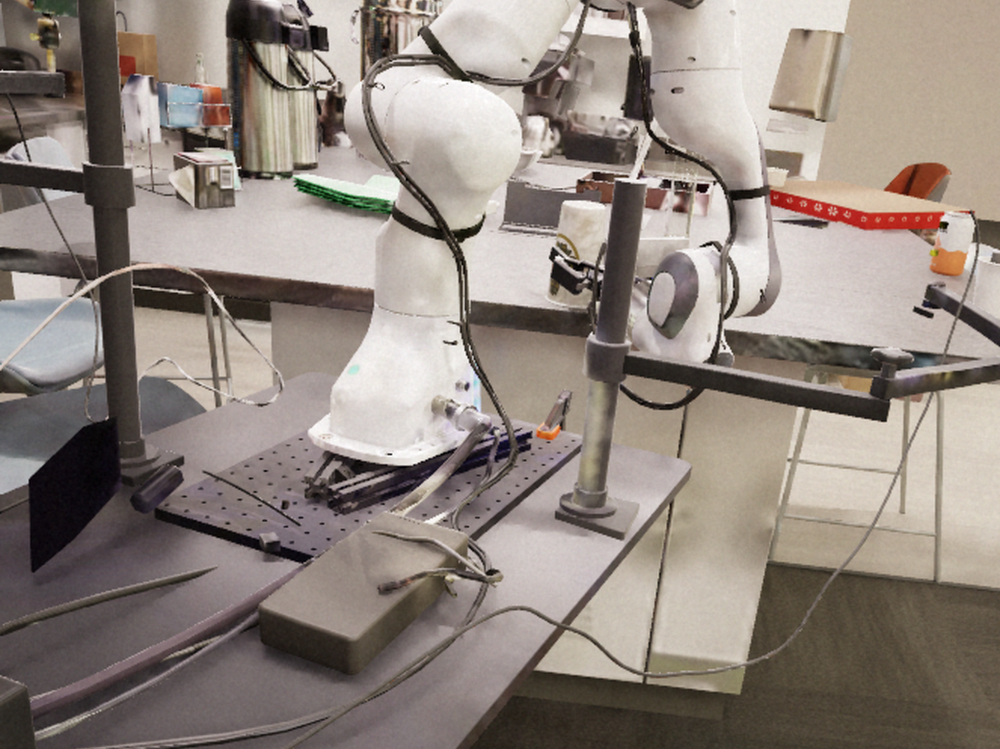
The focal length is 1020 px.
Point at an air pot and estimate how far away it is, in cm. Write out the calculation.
Location: (258, 76)
Edge pixels: (226, 87), (311, 85)
Size in pixels = sqrt((311 - 226)^2 + (87 - 85)^2) = 85 px
Physical size: about 18.7 cm
Distance = focal length * physical size / size in pixels = 1020 * 18.7 / 85 = 224.4 cm
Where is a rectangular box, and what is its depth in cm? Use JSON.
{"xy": [332, 633], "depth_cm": 82.1}
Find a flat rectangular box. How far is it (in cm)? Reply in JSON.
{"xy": [928, 214], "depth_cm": 268.4}
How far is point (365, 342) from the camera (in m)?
1.169
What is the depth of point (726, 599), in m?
2.091
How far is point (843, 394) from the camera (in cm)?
101.7
